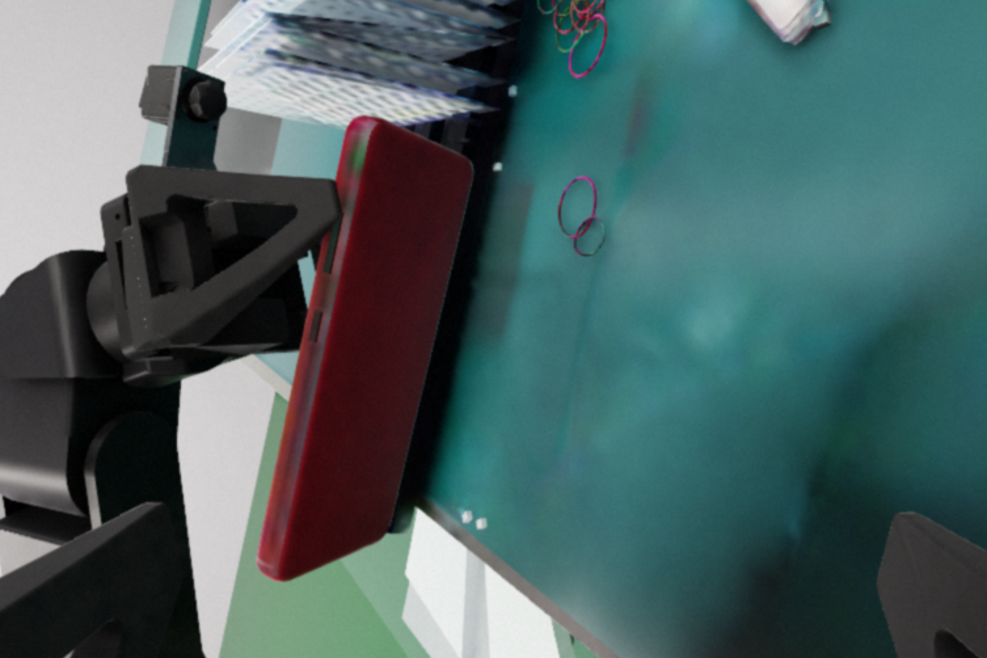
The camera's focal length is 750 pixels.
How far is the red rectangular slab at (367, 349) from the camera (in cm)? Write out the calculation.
True span ~ 16.9 cm
Edge pixels: (322, 566), (413, 132)
Span in the image = sqrt((413 - 322)**2 + (566 - 132)**2) = 443 px
Depth = focal length * true span / span in the image = 750 * 16.9 / 443 = 28.6 cm
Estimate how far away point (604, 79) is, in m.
0.378
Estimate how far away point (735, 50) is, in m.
0.304
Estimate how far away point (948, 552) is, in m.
0.089
